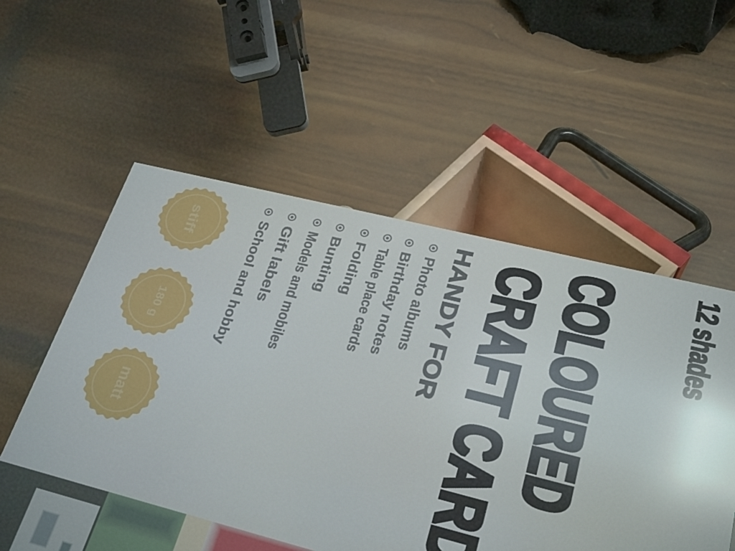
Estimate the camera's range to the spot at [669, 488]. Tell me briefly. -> Its depth is about 38.3 cm.
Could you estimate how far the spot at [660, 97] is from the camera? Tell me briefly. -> Roughly 60.9 cm.
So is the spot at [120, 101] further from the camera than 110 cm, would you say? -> nope
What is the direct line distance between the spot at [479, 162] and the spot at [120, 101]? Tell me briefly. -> Close to 25.7 cm.
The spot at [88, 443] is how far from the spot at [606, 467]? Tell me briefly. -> roughly 20.3 cm
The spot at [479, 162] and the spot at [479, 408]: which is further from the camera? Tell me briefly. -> It would be the spot at [479, 162].
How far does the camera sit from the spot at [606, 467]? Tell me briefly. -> Close to 38.8 cm.
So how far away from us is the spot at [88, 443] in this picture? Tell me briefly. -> 41.0 cm.
